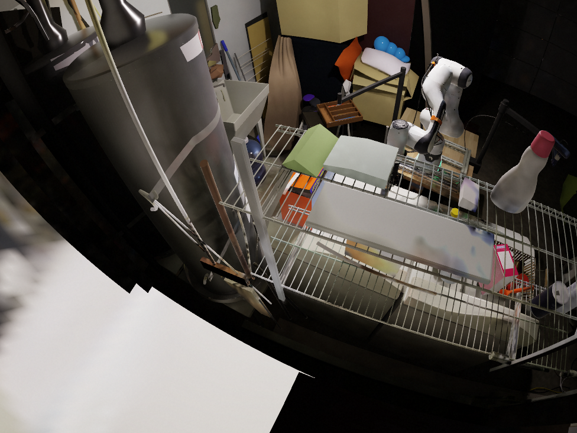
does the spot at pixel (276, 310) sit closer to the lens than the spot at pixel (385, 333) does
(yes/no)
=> No
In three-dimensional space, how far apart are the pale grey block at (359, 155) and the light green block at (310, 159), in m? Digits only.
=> 0.12
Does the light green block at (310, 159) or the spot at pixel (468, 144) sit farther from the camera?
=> spot at pixel (468, 144)
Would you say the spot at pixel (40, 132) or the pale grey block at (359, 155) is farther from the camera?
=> spot at pixel (40, 132)
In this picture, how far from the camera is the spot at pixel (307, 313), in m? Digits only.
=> 2.02
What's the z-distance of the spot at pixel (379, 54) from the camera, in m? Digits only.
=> 2.28
